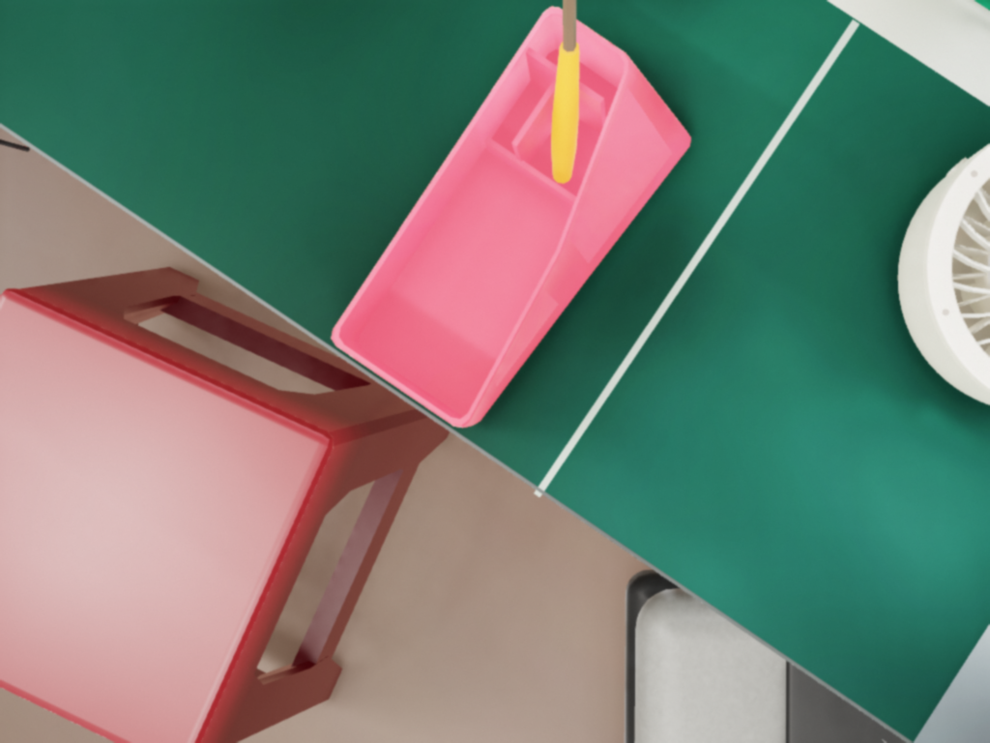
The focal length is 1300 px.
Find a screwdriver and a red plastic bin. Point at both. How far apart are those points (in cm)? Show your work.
Screwdriver: at (566, 135), depth ≈ 63.5 cm
Red plastic bin: at (512, 268), depth ≈ 68.4 cm
Offset in the image plane ≈ 6.6 cm
Depth offset = 68.4 - 63.5 = 4.9 cm
Straight-line distance = sqrt(offset in the image plane^2 + depth offset^2) = sqrt(6.6^2 + 4.9^2) = 8.2 cm
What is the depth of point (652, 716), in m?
1.233
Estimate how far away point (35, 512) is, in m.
0.987
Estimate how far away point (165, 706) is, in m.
0.980
